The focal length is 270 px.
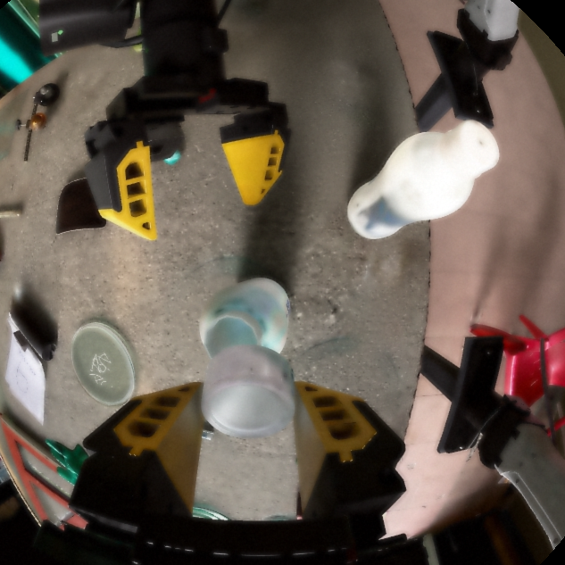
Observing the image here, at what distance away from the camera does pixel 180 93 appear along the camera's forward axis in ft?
0.390

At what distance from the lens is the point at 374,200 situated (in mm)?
226

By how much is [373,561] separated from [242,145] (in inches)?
9.81

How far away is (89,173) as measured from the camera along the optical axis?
124 millimetres

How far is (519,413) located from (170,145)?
482mm

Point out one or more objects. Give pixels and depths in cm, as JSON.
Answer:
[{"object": "white plastic bottle", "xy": [387, 204], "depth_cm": 20.1}, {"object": "dark thin rod", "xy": [37, 119], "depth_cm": 28.6}, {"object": "clear glass disc", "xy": [98, 349], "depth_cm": 34.5}]

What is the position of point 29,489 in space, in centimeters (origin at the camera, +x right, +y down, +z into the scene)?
(-86.0, 71.0, 40.2)

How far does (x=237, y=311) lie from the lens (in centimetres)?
19.2

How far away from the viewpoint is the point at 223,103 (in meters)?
0.137

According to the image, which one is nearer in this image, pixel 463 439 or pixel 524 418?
pixel 524 418

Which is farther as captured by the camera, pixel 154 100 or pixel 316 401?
pixel 154 100

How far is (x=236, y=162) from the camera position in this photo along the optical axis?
212mm

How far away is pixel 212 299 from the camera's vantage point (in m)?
0.206

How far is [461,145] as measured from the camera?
0.103 metres

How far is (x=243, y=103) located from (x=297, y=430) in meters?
0.191

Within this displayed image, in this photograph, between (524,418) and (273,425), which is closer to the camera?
(273,425)

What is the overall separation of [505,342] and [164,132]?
1197 mm

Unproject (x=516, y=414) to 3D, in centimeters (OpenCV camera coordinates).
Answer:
(28.3, 14.9, 20.4)
